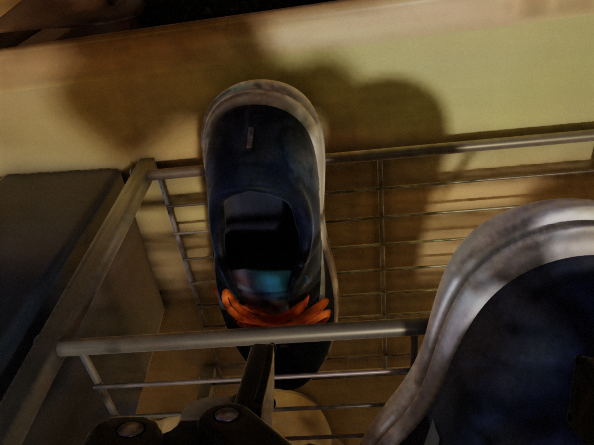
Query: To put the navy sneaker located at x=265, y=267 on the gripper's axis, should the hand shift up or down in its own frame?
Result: down
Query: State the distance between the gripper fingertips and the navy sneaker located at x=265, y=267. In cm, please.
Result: 32.6
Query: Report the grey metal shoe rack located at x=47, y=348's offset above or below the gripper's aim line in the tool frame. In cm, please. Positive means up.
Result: -5.3
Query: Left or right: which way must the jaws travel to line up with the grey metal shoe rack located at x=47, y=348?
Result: left
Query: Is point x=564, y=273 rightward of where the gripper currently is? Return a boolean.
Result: true
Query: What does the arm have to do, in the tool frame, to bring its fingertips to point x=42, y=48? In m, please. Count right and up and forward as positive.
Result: (-0.258, 0.128, 0.289)
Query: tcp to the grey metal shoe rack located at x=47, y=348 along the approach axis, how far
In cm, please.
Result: 11.6
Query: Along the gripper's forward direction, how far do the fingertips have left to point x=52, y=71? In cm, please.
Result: 29.4
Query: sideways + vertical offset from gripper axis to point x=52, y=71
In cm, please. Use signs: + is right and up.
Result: (-25.3, 11.1)
